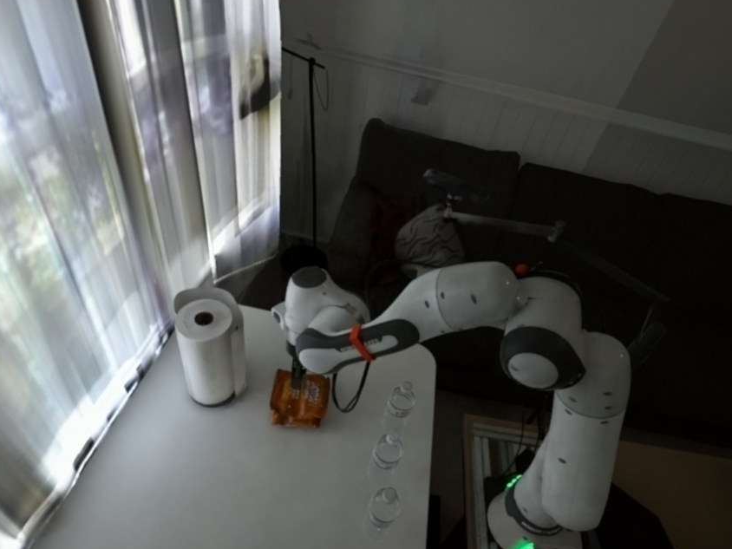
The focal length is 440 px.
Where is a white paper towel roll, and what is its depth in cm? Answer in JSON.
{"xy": [209, 384], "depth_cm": 109.6}
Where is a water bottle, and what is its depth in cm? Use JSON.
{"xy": [383, 452], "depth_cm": 98.6}
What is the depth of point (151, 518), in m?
0.958
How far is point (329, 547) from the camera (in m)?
0.974
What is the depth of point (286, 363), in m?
1.301
